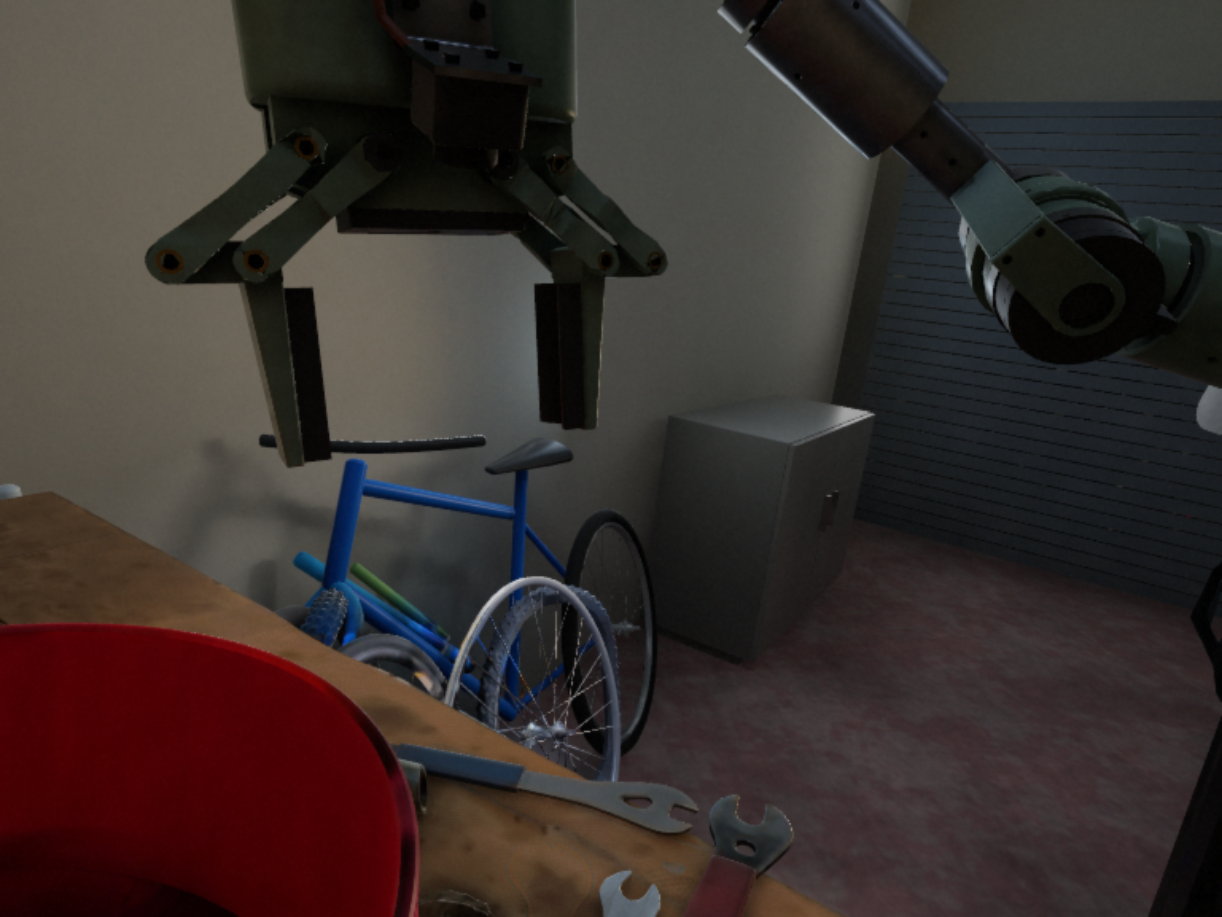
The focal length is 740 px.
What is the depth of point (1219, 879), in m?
0.767
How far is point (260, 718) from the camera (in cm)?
20.4
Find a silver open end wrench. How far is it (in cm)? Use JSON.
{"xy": [614, 898], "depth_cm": 36.1}
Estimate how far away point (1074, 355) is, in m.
0.464
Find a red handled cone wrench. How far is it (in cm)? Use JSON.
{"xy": [723, 876], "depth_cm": 38.3}
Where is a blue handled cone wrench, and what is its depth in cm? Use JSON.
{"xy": [653, 817], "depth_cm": 42.4}
